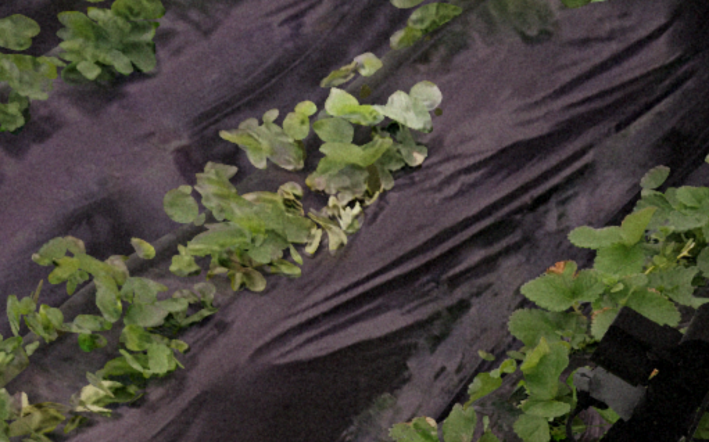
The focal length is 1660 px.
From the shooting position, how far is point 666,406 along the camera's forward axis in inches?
70.24

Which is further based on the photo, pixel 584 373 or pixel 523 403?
pixel 523 403

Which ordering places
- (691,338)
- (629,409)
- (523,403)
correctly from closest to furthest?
(691,338) < (629,409) < (523,403)

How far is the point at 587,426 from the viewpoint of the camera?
232.6 cm

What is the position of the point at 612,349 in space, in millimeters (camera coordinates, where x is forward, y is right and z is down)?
(1780, 276, 138)

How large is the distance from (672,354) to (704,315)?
53 mm

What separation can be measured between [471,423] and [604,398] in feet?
1.663

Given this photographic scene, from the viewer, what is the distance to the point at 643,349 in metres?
1.769

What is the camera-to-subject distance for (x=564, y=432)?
7.780 ft

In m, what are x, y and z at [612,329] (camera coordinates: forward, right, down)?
(1.773, 0.275, 0.115)

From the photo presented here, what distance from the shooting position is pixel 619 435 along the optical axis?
1836 millimetres

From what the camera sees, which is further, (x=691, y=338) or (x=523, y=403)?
(x=523, y=403)

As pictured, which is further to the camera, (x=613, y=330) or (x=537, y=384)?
(x=537, y=384)

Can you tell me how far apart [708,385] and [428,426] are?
673 mm

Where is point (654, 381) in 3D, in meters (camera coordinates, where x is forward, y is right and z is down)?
(1.798, 0.324, 0.174)

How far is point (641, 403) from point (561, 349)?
546 millimetres

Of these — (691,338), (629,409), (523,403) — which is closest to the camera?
(691,338)

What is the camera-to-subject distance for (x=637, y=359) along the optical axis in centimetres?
177.6

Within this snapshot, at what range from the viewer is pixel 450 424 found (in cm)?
231.9

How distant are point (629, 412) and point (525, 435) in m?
0.432

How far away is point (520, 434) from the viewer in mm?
2266

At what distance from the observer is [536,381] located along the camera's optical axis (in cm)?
233.2

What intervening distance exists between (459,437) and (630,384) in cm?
55.4
